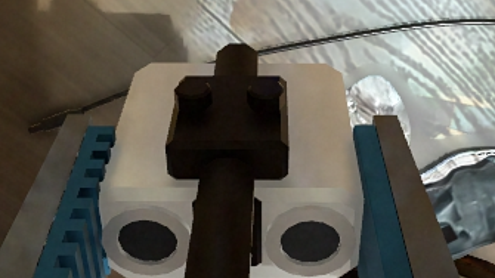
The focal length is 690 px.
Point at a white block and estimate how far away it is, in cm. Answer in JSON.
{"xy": [222, 138], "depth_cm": 8.9}
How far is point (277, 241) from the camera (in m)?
0.093
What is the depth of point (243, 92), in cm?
9.8
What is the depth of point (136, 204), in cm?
9.1
